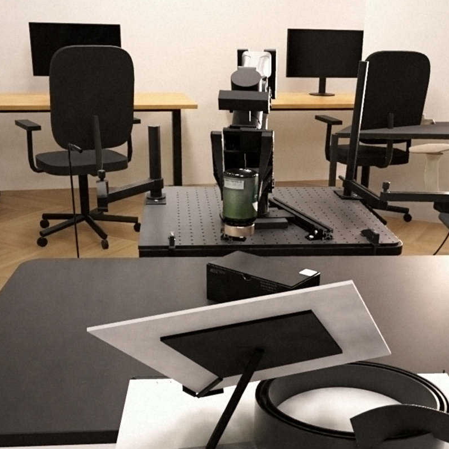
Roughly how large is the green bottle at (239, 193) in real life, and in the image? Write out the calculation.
Physical span: about 10.8 cm
Endpoints: (239, 227), (240, 168)
Span in the image = sqrt((240 - 239)^2 + (227 - 168)^2) = 59 px
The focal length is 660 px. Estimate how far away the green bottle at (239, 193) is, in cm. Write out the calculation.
Distance = focal length * physical span / span in the image = 660 * 10.8 / 59 = 120.8 cm
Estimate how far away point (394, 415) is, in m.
0.63
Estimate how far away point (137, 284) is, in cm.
137.8
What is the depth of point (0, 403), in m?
0.94
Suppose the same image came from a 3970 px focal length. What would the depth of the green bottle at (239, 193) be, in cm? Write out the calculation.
Distance = focal length * physical span / span in the image = 3970 * 10.8 / 59 = 726.7 cm
